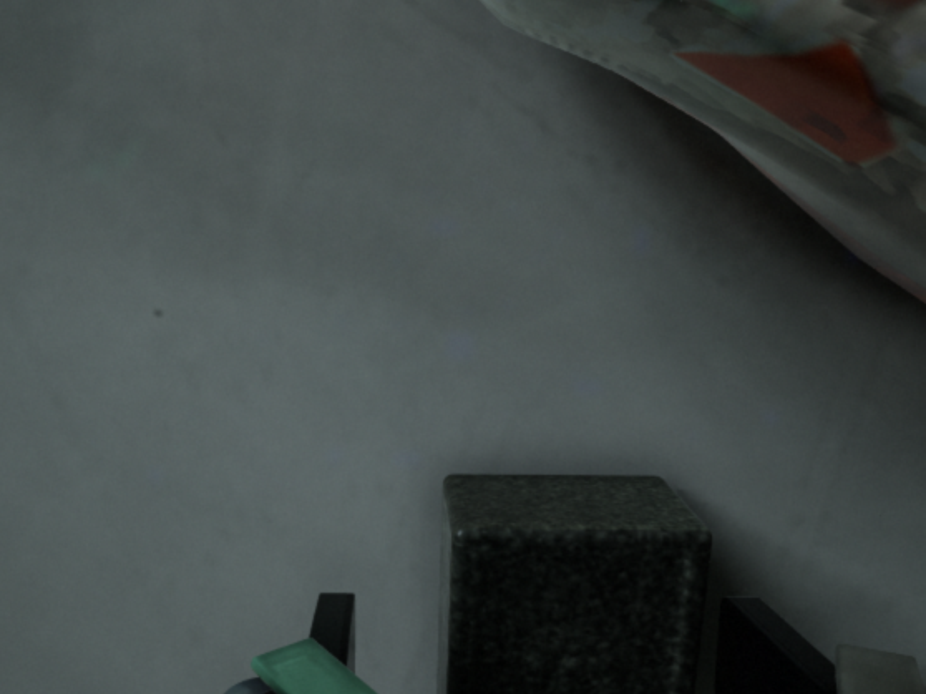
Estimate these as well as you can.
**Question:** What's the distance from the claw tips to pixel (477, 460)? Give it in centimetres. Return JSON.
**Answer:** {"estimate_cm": 3.7}

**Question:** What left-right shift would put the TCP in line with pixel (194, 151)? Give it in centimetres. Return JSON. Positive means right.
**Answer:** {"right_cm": -6.8}

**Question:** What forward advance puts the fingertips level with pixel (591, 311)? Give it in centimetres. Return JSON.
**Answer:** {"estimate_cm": 2.0}

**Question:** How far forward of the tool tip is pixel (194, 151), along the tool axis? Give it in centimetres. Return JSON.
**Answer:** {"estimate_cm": 1.7}

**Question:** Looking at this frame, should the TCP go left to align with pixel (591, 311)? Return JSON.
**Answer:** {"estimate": false}

